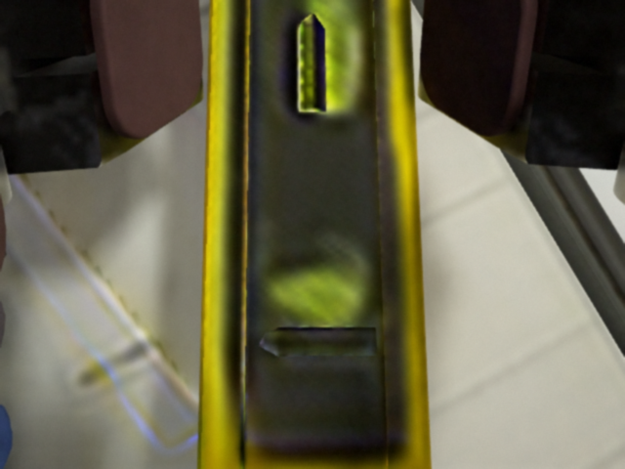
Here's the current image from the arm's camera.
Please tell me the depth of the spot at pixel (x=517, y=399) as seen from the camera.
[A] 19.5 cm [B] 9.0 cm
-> A
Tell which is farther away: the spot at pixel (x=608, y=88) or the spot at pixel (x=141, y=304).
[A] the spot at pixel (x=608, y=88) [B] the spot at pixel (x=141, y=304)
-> B
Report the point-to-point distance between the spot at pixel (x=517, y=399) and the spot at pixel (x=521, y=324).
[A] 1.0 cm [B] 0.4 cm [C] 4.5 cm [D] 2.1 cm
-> D
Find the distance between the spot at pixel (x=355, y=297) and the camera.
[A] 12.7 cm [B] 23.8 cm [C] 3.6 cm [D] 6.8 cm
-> A
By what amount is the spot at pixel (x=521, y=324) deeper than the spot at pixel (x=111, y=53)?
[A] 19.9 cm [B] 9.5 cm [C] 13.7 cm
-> B
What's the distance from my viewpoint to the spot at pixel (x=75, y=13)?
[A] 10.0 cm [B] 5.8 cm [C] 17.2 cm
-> A
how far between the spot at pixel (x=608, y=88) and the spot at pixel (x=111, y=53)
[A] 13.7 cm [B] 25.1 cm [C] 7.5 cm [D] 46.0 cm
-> C
